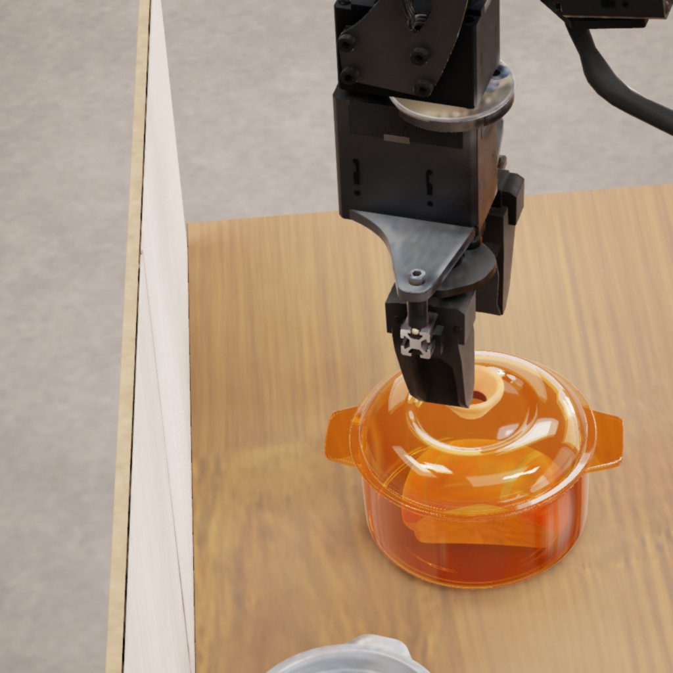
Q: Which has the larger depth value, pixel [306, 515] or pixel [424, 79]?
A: Farther: pixel [306, 515]
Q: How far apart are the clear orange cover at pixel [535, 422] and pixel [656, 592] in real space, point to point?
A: Looks like 7.4 centimetres.
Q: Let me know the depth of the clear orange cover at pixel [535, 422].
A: The clear orange cover at pixel [535, 422] sits about 89.3 centimetres away.
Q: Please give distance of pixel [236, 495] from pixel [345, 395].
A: It comes to 6.7 centimetres.
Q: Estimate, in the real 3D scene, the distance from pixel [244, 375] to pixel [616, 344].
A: Best guess: 14.6 centimetres.
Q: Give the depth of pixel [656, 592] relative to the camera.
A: I'd estimate 90.0 centimetres.
